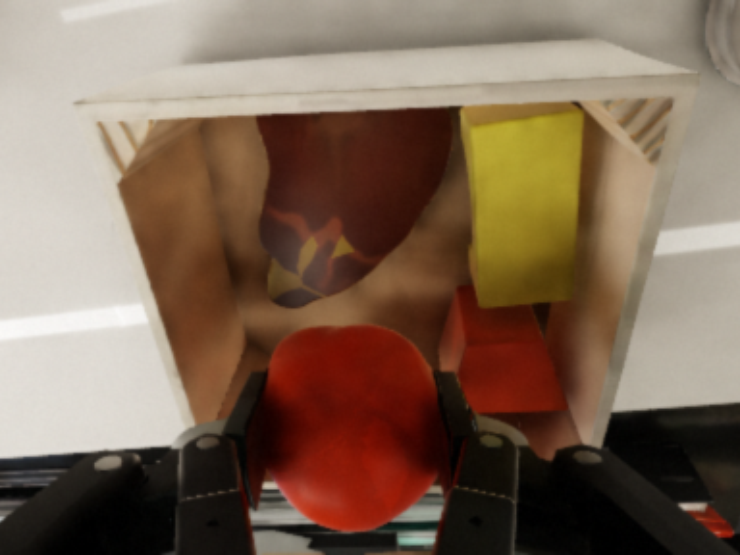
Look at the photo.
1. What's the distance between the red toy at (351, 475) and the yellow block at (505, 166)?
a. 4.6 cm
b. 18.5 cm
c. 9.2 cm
c. 9.2 cm
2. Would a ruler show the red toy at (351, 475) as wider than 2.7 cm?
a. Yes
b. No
a. Yes
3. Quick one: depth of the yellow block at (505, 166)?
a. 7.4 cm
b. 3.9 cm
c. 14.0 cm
c. 14.0 cm
